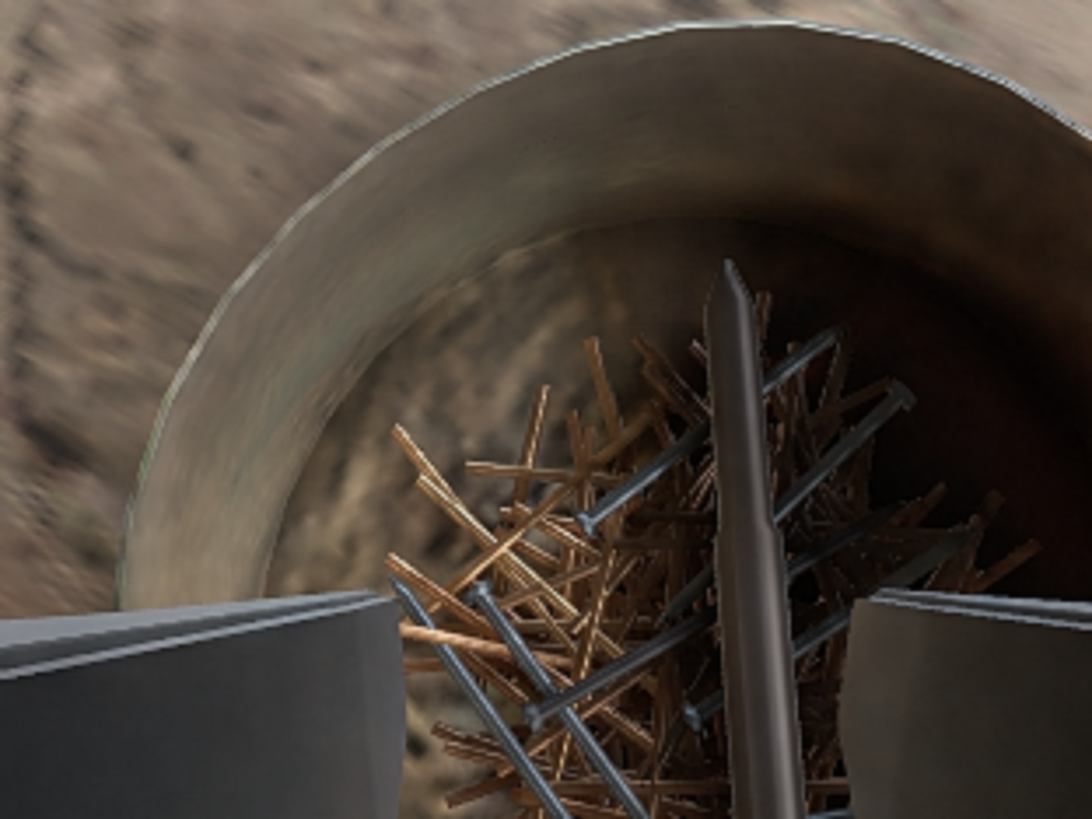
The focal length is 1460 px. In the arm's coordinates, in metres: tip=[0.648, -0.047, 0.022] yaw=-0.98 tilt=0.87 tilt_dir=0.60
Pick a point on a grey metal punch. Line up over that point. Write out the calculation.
Grey metal punch: at (761, 782)
Where the gripper would land: (607, 699)
Gap right in the picture ≈ 0.015 m
Gap up in the picture ≈ -0.008 m
Picture right, in the arm's axes = (cos(yaw), sin(yaw)) = (cos(-0.98), sin(-0.98)) = (0.557, -0.830)
Picture up, in the arm's axes = (-sin(yaw), cos(yaw)) = (0.830, 0.557)
Move = gap right × picture right + gap up × picture up = 0.015 × (0.557, -0.830) + (-0.008) × (0.830, 0.557) = (0.002, -0.017) m
Target = tip + move = (0.648, -0.047) + (0.002, -0.017) = (0.650, -0.064) m
Length of the move = √(0.002² + (-0.017)²) = 0.017 m
Lined up before moving (within 0.02 m)? 0.017 < 0.02, so yes
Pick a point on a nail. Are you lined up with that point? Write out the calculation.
Nail: at (544, 789)
Where the gripper would land: (607, 699)
Gap right in the picture ≈ -0.008 m
Gap up in the picture ≈ -0.009 m
Picture right, in the arm's axes = (cos(yaw), sin(yaw)) = (cos(-0.98), sin(-0.98)) = (0.557, -0.830)
Picture up, in the arm's axes = (-sin(yaw), cos(yaw)) = (0.830, 0.557)
Move = gap right × picture right + gap up × picture up = -0.008 × (0.557, -0.830) + (-0.009) × (0.830, 0.557) = (-0.012, 0.002) m
Target = tip + move = (0.648, -0.047) + (-0.012, 0.002) = (0.636, -0.045) m
Length of the move = √((-0.012)² + 0.002²) = 0.012 m
Lined up (within 0.02 m)? 0.012 < 0.02, so yes
